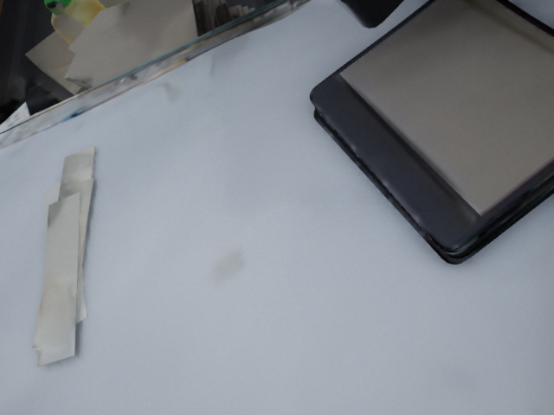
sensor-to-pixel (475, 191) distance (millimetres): 336
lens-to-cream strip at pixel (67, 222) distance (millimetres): 529
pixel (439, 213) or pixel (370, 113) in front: pixel (439, 213)
